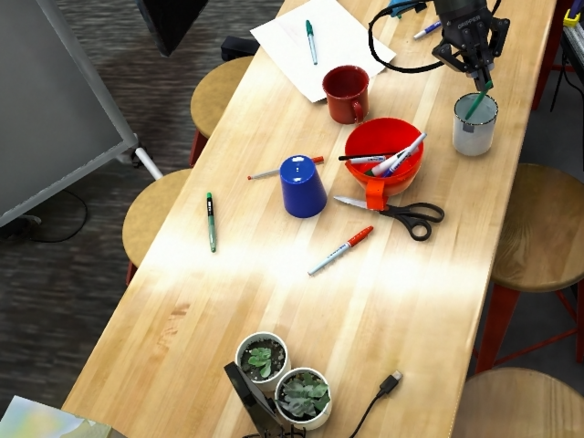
breadth of the blue cup at (297, 171):
7.3 centimetres
breadth of the dark red mug at (353, 84):
8.3 centimetres
the blue cup at (297, 171) span:
11.6 centimetres
the black speaker or the dark red mug at (353, 84) nearer camera:
The black speaker
